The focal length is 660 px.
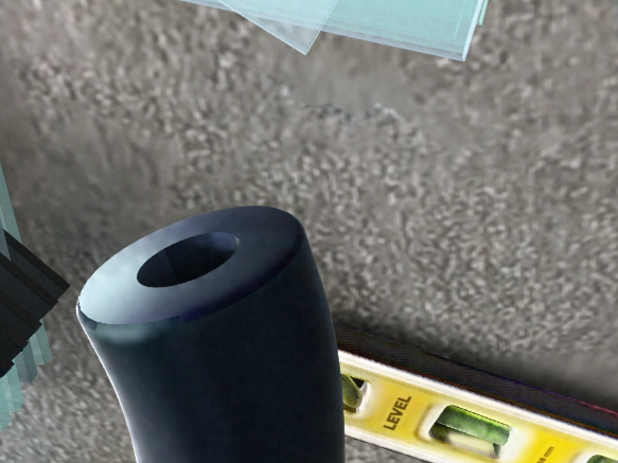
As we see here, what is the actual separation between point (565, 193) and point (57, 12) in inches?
7.48

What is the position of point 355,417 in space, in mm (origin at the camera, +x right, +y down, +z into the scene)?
(20, 79, 277)

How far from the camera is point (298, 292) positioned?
96 millimetres

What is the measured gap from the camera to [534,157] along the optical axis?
236 mm

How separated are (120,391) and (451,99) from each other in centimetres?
16.7

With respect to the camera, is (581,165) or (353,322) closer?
(581,165)

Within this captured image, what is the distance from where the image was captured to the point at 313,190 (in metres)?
0.250

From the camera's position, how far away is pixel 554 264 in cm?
25.4

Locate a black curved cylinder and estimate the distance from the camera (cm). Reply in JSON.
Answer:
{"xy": [205, 376], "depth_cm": 9.1}

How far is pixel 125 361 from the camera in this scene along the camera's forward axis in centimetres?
9.3

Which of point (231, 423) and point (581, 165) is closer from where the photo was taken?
point (231, 423)

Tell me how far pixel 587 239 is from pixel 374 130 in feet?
0.293

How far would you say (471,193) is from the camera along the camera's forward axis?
0.245m

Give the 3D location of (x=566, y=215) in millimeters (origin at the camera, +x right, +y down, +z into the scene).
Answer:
(94, -6, 245)

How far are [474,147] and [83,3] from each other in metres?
0.145

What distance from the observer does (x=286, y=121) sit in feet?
0.786

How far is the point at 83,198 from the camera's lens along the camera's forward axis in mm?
262

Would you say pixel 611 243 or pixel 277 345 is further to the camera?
pixel 611 243
